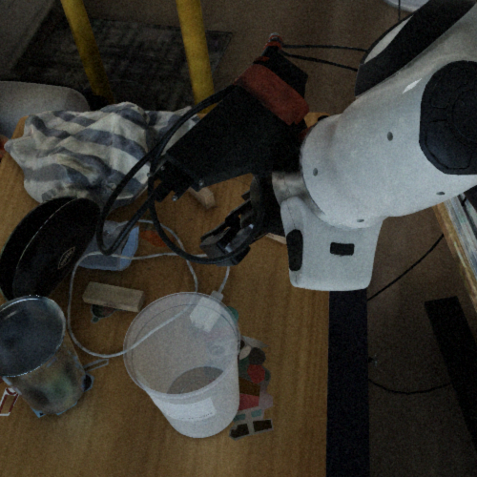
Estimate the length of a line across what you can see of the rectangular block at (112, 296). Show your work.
True size ≈ 7.8 cm
Edges: (84, 291), (143, 302)
Size in the image = √((143 - 84)² + (302 - 291)²) = 60 px
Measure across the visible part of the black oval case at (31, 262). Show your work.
True size ≈ 16.0 cm
Edges: (5, 299), (81, 197)
Size in the image = √((81 - 5)² + (299 - 197)²) = 127 px
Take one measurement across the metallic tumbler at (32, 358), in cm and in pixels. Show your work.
True size ≈ 8.9 cm
Edges: (10, 386), (65, 319)
Size in the image = √((65 - 10)² + (386 - 319)²) = 87 px
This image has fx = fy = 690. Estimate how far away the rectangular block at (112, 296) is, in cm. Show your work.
Distance from the camera = focal length × true size / size in the image = 690 × 7.8 / 60 = 89.7 cm
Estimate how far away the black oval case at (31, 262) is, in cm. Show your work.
Distance from the camera = focal length × true size / size in the image = 690 × 16.0 / 127 = 86.9 cm
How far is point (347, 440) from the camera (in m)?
1.28
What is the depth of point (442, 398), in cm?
173.5
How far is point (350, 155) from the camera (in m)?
0.45
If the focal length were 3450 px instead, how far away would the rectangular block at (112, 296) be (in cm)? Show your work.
Distance from the camera = focal length × true size / size in the image = 3450 × 7.8 / 60 = 448.5 cm
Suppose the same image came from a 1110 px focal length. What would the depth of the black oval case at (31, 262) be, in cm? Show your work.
Distance from the camera = focal length × true size / size in the image = 1110 × 16.0 / 127 = 139.8 cm
